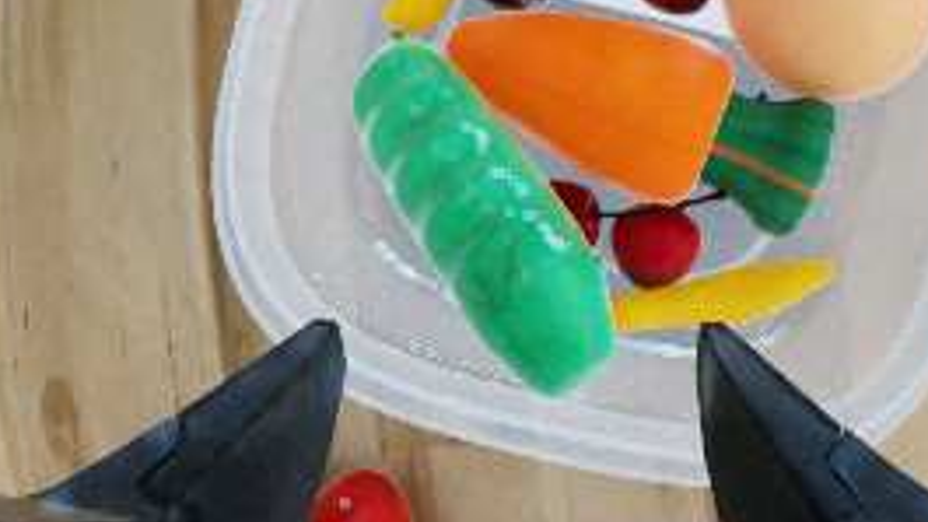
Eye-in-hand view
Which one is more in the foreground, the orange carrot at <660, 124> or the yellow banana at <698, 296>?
the orange carrot
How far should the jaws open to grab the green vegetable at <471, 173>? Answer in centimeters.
2.9 centimetres
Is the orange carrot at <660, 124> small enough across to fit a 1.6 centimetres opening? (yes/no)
no
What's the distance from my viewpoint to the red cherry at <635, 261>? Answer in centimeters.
17.8 centimetres
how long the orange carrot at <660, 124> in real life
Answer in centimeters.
9.2 centimetres
